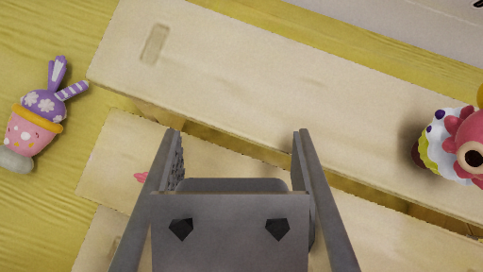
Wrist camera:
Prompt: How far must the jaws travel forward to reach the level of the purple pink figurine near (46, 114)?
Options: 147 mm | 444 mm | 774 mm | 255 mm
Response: 147 mm

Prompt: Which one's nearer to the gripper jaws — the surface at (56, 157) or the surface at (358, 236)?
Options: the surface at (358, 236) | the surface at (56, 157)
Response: the surface at (358, 236)

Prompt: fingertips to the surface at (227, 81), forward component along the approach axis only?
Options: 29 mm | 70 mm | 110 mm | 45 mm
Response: 45 mm

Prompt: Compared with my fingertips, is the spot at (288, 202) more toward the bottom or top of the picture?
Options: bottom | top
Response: bottom

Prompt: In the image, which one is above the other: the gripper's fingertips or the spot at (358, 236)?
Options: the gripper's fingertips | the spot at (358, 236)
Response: the gripper's fingertips

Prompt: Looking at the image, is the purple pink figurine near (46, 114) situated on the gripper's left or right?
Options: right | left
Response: left

